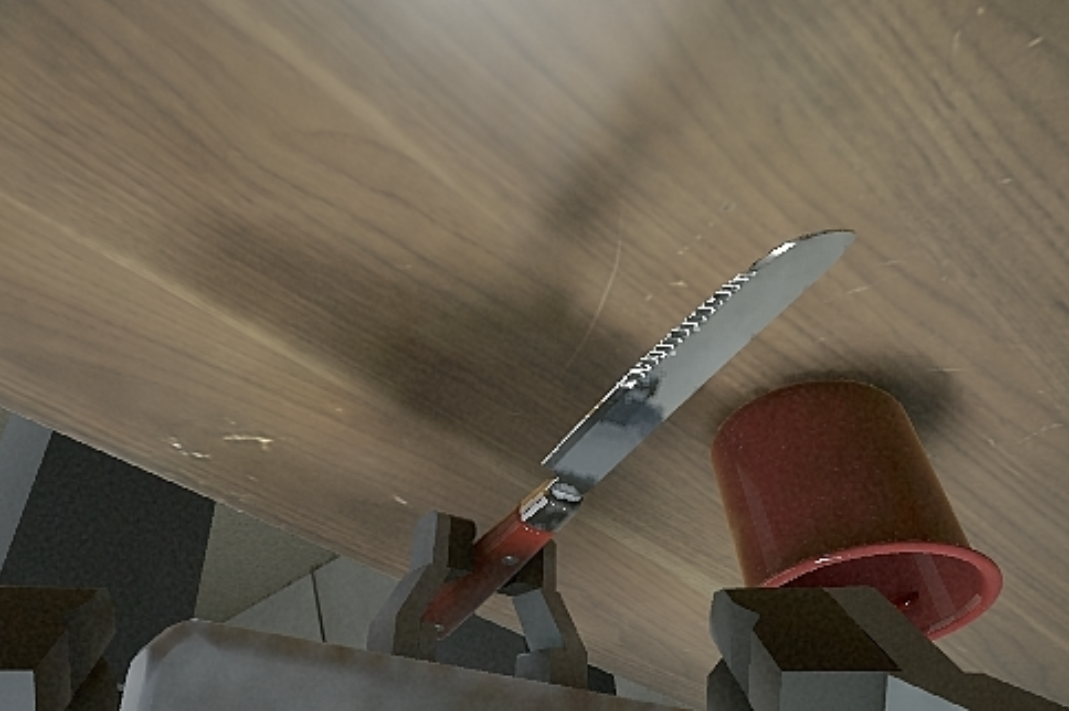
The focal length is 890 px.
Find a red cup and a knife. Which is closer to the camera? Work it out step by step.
Red cup: at (871, 520), depth: about 31.2 cm
Knife: at (696, 352), depth: about 21.3 cm
Depths: 21.3 < 31.2
Closer to the camera: knife
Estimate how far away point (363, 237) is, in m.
0.308
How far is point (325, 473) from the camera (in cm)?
40.9
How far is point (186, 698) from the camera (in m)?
0.218
